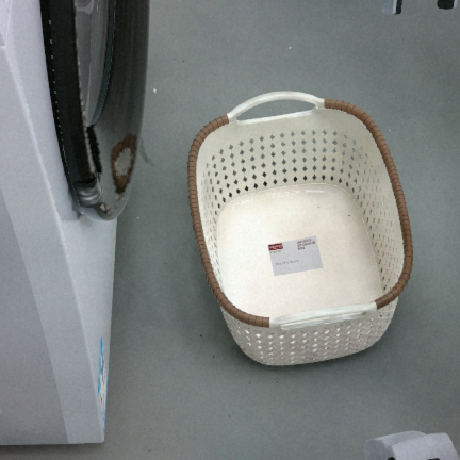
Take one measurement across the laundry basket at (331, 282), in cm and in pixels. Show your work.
True size ≈ 23.8 cm
Edge pixels: (198, 248), (405, 202)
Size in the image = √((405 − 198)² + (248 − 202)²) = 212 px
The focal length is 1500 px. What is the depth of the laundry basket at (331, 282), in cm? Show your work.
Distance = focal length × true size / size in the image = 1500 × 23.8 / 212 = 168.4 cm
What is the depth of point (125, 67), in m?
1.610
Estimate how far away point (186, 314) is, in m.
1.790
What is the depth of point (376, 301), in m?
1.612
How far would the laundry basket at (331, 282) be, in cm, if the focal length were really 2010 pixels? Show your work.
Distance = focal length × true size / size in the image = 2010 × 23.8 / 212 = 225.7 cm
